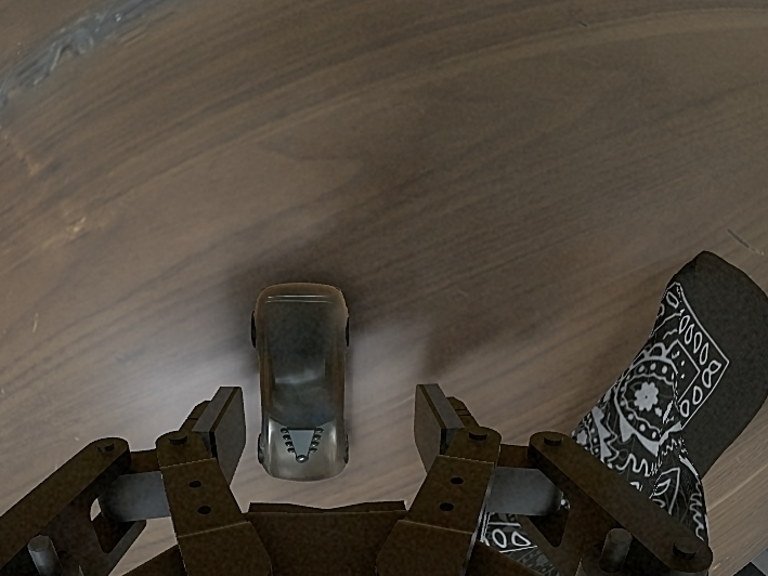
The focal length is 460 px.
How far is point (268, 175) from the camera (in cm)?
16.3
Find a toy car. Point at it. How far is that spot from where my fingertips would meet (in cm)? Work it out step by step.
Where the fingertips would meet: pixel (329, 414), depth ≈ 15.3 cm
Toy car: pixel (301, 348), depth ≈ 15.6 cm
Ahead = object depth - fingertip depth = 15.6 - 15.3 = 0.3 cm
Right of the fingertips ≈ -1.0 cm
Down from the fingertips ≈ -2.2 cm
Straight-line distance = sqrt(ahead^2 + right^2 + down^2) = sqrt(0.3^2 + (-1.0)^2 + (-2.2)^2) = 2.4 cm
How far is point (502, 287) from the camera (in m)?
0.179
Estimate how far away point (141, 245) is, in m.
0.164
